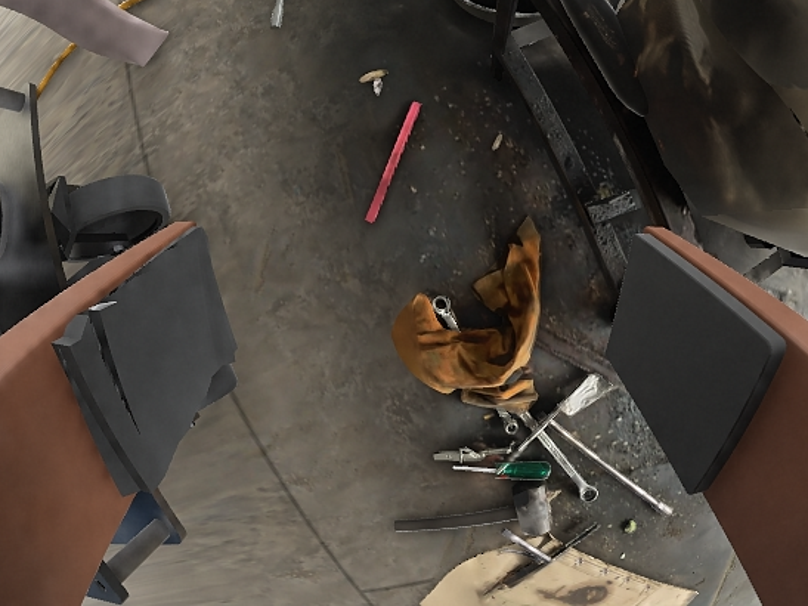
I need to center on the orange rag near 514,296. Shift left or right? right
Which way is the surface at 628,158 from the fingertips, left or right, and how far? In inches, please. right: 5.8
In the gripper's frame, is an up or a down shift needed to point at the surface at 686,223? down
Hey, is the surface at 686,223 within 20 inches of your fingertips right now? Yes
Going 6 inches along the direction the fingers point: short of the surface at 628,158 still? Yes
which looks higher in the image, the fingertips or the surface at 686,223 The surface at 686,223
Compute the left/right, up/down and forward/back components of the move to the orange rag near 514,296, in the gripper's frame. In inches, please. right: 4.5, down: 7.9, forward: 14.6
